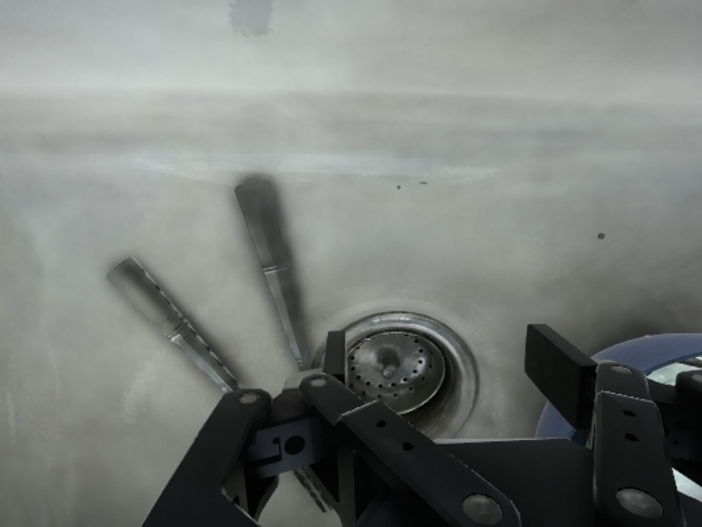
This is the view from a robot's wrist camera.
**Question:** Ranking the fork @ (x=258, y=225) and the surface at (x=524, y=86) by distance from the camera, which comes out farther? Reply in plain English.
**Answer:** That would be the fork @ (x=258, y=225).

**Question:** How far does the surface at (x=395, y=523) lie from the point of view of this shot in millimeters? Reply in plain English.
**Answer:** 69mm from the camera.

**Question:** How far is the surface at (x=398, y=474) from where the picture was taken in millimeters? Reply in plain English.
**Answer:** Around 72mm.

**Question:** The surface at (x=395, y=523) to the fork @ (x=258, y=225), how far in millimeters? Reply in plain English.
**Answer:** It comes to 184mm.

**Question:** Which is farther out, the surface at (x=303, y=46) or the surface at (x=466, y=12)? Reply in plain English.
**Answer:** My answer is the surface at (x=303, y=46).

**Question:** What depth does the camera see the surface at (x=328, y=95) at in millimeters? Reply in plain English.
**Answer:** Its depth is about 185mm.

